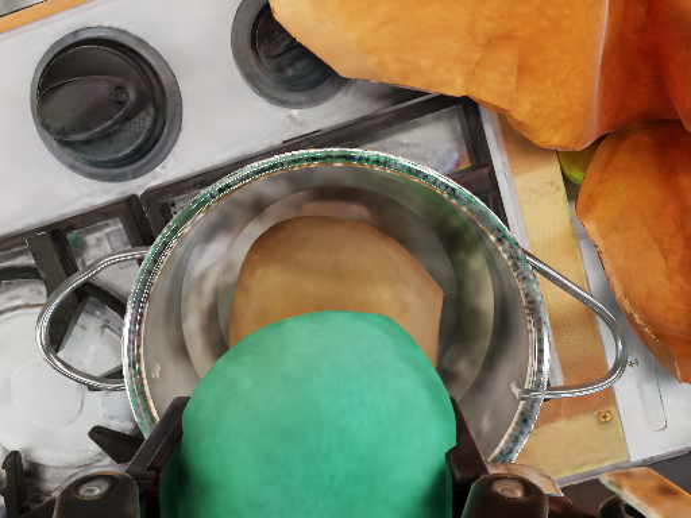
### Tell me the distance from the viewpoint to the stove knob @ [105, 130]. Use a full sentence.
The stove knob @ [105, 130] appears at a camera distance of 22.9 centimeters.

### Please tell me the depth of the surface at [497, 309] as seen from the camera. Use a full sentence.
From the lens, the surface at [497, 309] is about 22.2 centimeters away.

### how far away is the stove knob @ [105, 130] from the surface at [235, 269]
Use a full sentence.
Taking depth into account, the surface at [235, 269] and the stove knob @ [105, 130] are 7.1 centimeters apart.

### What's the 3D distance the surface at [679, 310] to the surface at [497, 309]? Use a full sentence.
Measured point to point, the surface at [679, 310] and the surface at [497, 309] are 9.4 centimeters apart.

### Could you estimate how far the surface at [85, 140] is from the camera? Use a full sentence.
The distance from the camera to the surface at [85, 140] is 23.3 centimeters.

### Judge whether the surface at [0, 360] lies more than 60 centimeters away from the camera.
Nope

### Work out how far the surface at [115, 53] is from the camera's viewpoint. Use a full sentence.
The camera depth at the surface at [115, 53] is 22.6 centimeters.

